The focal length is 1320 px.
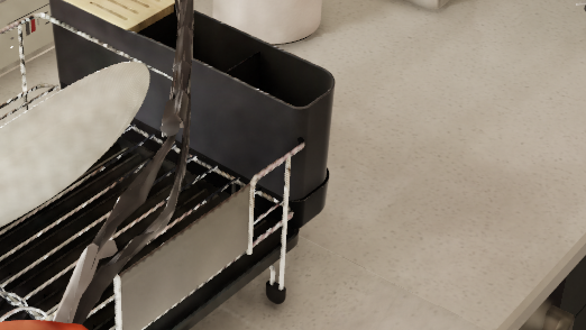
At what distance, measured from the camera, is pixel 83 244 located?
1115mm

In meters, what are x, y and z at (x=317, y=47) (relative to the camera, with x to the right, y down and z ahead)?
(0.028, -0.136, 1.527)

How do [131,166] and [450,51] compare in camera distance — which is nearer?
[131,166]

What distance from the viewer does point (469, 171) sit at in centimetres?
134.3

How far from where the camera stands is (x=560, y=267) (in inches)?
49.03

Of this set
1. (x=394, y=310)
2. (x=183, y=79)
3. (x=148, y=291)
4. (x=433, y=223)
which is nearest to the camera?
(x=183, y=79)

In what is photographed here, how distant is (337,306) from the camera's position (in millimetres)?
1167

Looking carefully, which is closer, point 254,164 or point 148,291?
point 148,291

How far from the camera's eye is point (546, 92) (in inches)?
57.97

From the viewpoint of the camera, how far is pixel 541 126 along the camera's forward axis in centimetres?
141.7

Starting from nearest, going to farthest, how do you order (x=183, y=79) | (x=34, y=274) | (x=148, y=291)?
(x=183, y=79)
(x=148, y=291)
(x=34, y=274)

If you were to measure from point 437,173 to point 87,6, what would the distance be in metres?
0.393

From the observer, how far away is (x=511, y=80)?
1.490 m

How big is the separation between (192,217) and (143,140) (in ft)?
0.300

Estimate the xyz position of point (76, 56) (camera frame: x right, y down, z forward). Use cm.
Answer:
(-20.1, -10.1, 123.1)

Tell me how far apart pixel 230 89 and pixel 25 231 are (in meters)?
0.215

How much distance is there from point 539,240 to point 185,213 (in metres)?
0.357

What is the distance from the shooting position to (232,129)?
113.3 cm

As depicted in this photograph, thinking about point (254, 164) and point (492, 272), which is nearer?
point (254, 164)

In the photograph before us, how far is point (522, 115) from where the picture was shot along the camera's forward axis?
4.701 ft

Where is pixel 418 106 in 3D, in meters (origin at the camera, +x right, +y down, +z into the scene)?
(0.137, -0.064, 1.437)

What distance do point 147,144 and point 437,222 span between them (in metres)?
0.287

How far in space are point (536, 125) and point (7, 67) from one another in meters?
0.579
